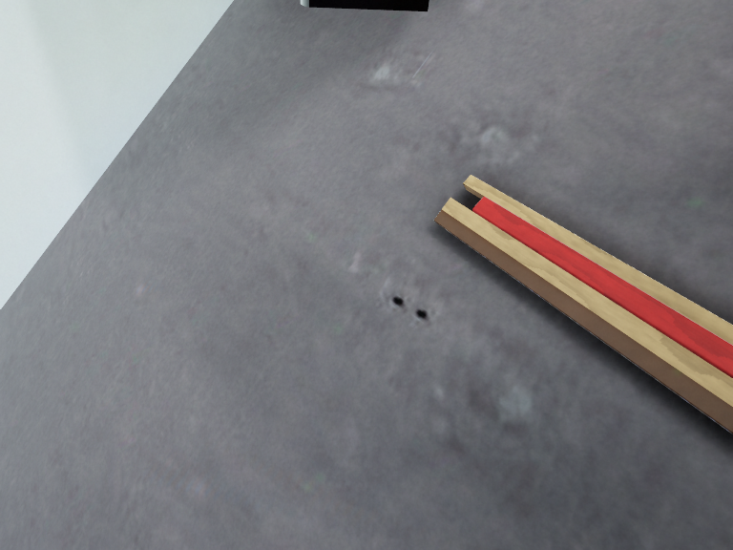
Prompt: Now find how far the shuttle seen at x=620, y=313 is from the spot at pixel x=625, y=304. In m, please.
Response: 0.003 meters.

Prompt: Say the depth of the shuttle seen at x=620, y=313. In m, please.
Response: 0.121 meters.

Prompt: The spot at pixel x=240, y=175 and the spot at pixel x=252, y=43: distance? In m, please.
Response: 0.114 meters.

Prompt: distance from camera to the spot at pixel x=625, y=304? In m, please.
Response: 0.120 meters.

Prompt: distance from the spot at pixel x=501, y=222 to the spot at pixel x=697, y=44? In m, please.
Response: 0.089 meters.

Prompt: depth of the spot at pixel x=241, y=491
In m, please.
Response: 0.167 meters.

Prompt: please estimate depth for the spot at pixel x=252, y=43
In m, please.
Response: 0.294 meters.

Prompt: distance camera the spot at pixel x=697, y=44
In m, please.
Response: 0.145 meters.

